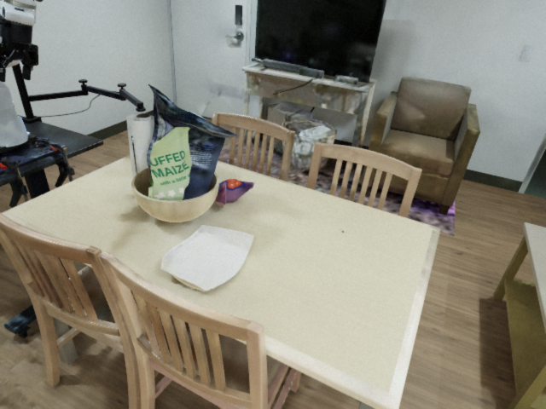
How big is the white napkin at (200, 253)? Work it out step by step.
True size ≈ 20.2 cm
Opposite edges: (175, 245), (240, 267)
Size in the image = √((240 − 175)² + (267 − 245)²) = 69 px
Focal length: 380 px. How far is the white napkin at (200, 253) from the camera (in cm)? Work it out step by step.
Distance from the camera = focal length × true size ÷ size in the image = 380 × 20.2 ÷ 69 = 111.2 cm
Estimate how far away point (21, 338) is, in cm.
172.8
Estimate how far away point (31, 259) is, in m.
1.09
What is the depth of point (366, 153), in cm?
162.2
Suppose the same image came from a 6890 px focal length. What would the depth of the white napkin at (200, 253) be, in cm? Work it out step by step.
Distance from the camera = focal length × true size ÷ size in the image = 6890 × 20.2 ÷ 69 = 2017.1 cm
